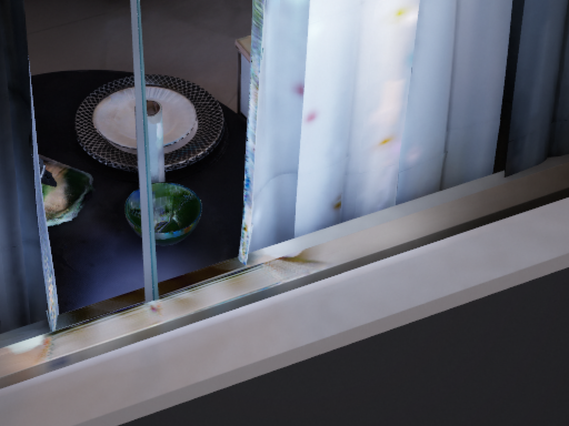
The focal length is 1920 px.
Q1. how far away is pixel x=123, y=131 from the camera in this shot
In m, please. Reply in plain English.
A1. In camera coordinates, pixel x=123, y=131 has a depth of 3.54 metres.

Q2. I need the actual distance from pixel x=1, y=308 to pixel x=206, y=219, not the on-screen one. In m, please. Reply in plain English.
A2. In the real scene, pixel x=1, y=308 and pixel x=206, y=219 are separated by 0.46 metres, point to point.

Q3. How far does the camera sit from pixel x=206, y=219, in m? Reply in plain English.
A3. From the viewpoint of this photo, pixel x=206, y=219 is 3.40 metres away.

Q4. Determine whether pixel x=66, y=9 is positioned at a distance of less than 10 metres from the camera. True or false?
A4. true

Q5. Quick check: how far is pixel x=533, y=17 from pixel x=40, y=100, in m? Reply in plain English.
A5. The vector from pixel x=533, y=17 to pixel x=40, y=100 has a length of 1.03 metres.

